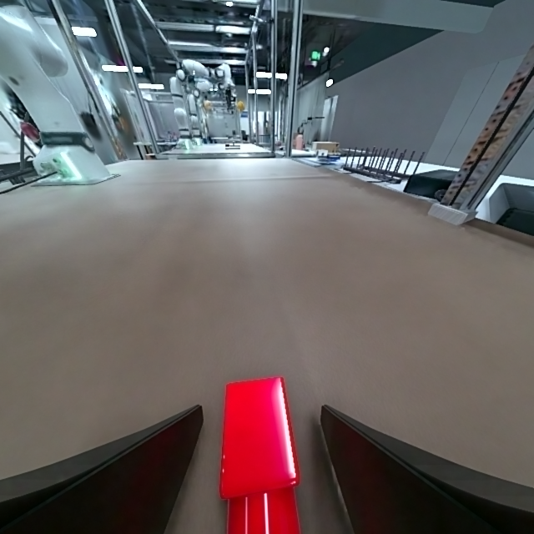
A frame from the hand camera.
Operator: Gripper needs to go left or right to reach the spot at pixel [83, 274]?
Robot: Left
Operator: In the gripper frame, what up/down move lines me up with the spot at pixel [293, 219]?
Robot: Up: 10.8 cm
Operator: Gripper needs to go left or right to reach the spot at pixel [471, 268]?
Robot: Right
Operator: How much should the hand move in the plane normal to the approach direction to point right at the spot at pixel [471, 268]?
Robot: Right: 26.2 cm, up: 4.4 cm
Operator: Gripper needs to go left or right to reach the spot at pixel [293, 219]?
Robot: Right
